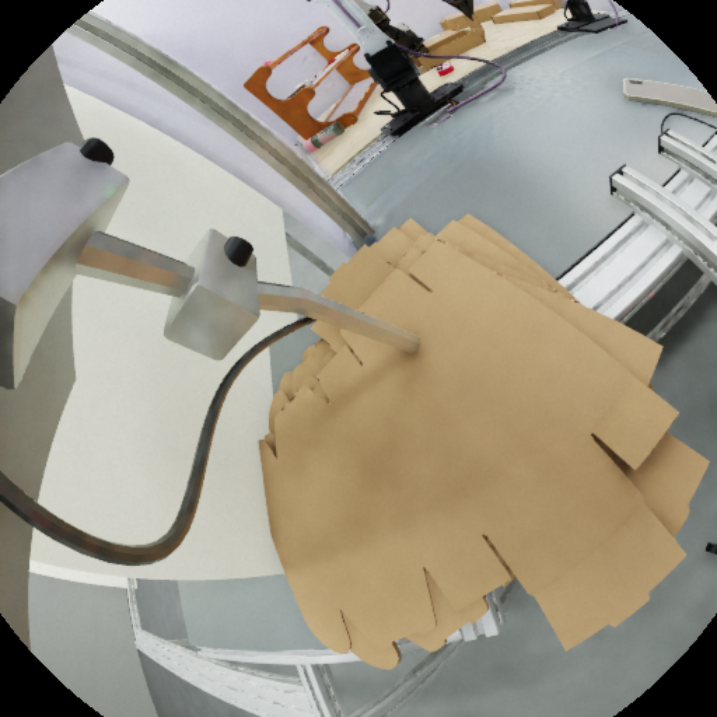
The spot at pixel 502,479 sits 167 mm from the camera.
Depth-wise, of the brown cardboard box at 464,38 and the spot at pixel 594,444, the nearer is the spot at pixel 594,444.
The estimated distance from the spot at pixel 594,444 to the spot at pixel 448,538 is 111 mm.
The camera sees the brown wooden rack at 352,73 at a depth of 825 mm.
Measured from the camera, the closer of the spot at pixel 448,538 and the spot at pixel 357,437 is the spot at pixel 448,538.
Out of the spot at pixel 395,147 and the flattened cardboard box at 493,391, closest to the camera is the flattened cardboard box at 493,391.
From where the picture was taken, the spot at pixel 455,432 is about 200 mm away.
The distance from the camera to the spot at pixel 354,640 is 171 mm.
